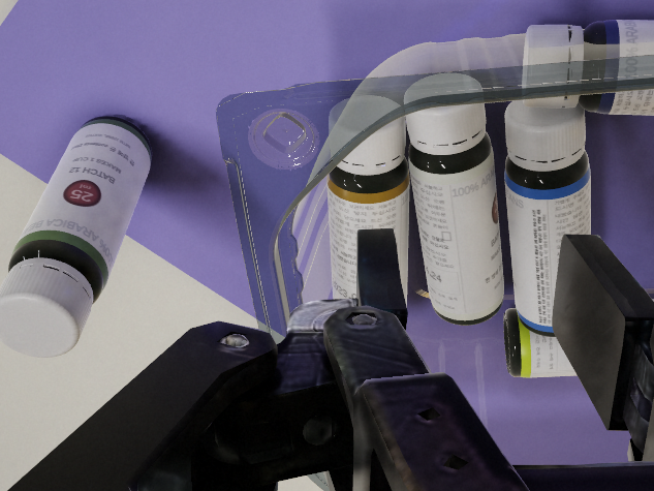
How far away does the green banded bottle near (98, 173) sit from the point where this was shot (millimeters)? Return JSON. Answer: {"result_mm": 233}
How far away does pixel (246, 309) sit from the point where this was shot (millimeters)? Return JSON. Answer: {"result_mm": 305}
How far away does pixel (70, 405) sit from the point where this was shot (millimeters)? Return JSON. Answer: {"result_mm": 347}
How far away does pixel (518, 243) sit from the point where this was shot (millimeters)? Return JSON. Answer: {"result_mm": 252}
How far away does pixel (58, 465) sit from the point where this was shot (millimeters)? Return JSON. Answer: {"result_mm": 94}
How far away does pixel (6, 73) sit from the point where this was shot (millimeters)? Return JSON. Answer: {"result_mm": 250}
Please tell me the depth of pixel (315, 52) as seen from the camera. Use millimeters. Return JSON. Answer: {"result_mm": 240}
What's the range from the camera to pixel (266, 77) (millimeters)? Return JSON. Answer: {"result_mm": 246}
